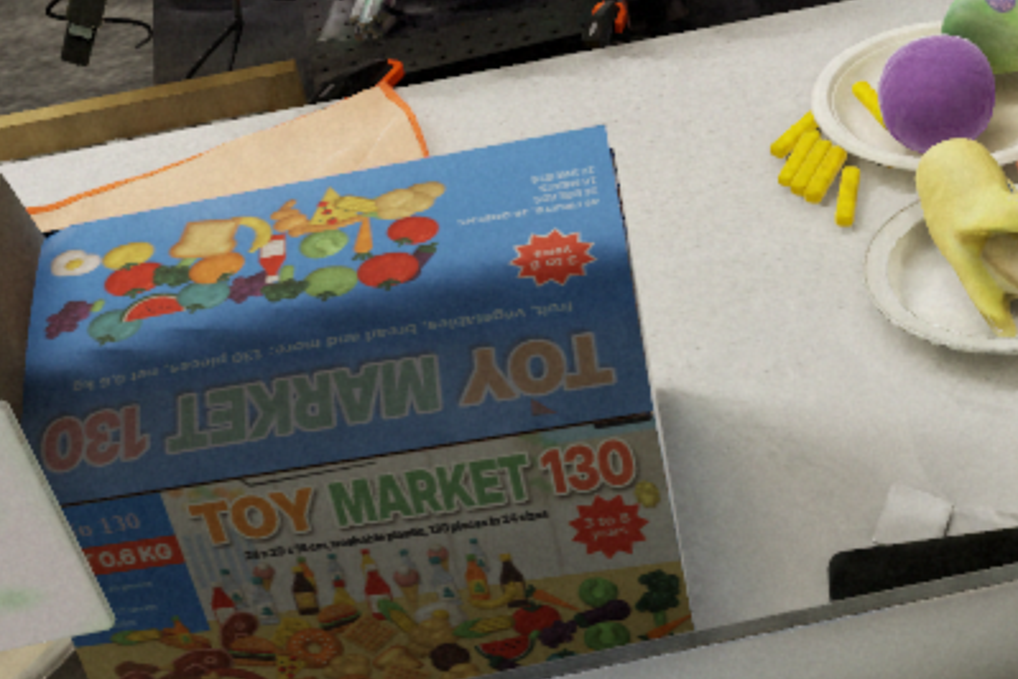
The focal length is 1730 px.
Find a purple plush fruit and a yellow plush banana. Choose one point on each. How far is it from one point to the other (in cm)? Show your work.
Purple plush fruit: pixel (960, 103), depth ~ 106.1 cm
Yellow plush banana: pixel (1006, 236), depth ~ 96.5 cm
Offset in the image plane ~ 8.8 cm
Depth offset = 106.1 - 96.5 = 9.6 cm
Straight-line distance = sqrt(offset in the image plane**2 + depth offset**2) = sqrt(8.8**2 + 9.6**2) = 13.0 cm
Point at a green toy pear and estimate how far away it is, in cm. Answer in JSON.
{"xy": [1014, 42], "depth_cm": 110.9}
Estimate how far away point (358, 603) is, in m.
0.766
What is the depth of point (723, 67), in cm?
121.4
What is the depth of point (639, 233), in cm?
108.0
